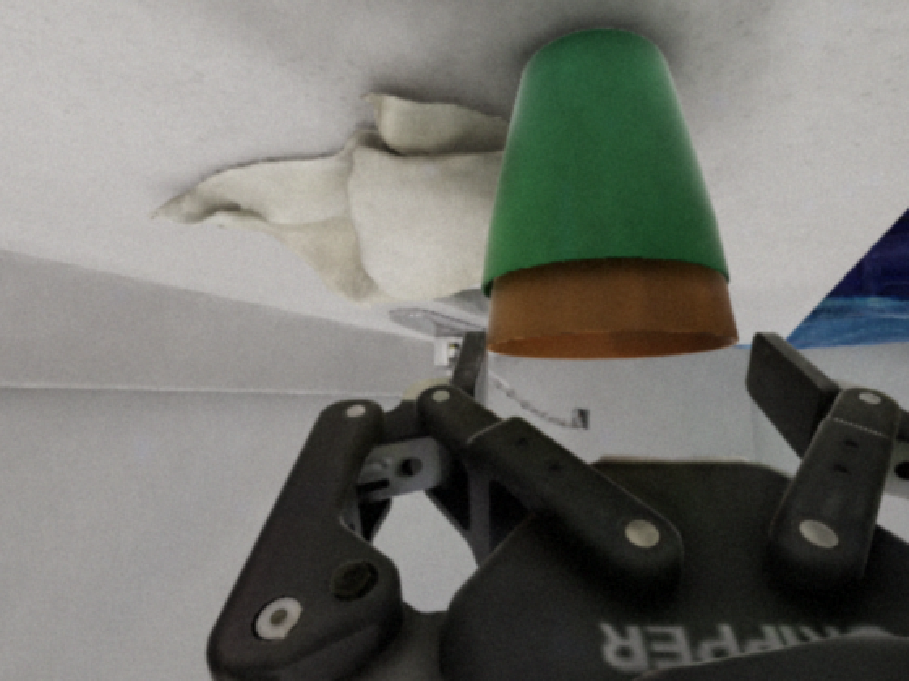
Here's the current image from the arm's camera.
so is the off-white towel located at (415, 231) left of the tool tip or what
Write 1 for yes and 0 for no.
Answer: 1
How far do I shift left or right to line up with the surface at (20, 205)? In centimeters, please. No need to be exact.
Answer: Left: 33 cm.
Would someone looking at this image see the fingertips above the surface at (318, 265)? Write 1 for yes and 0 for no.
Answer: 0.
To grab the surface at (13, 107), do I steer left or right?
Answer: Left.
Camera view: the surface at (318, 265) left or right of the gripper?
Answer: Left.
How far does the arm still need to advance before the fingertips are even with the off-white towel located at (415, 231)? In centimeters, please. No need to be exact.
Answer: 6 cm.
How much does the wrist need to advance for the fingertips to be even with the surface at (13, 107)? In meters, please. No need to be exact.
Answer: 0.05 m.
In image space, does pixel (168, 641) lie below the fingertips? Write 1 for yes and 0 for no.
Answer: 1.
